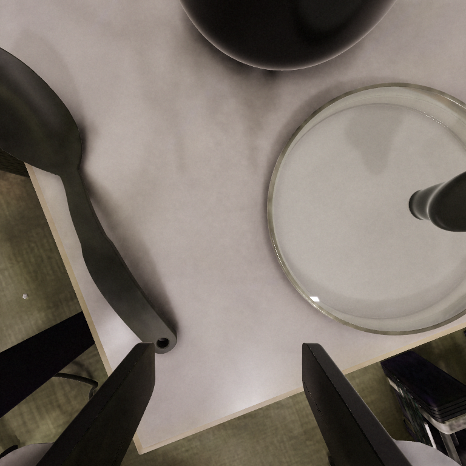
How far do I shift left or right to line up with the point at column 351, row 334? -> 124 mm right.
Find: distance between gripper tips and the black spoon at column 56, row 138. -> Approximately 246 mm.
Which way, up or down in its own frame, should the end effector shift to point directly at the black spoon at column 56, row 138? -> Up.
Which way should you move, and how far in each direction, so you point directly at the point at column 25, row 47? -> 214 mm left, 246 mm up.
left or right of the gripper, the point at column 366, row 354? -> Right.
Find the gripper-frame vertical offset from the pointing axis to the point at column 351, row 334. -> 52 mm down.
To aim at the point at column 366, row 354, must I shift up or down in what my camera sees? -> Down.
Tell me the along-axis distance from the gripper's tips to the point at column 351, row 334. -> Approximately 80 mm.
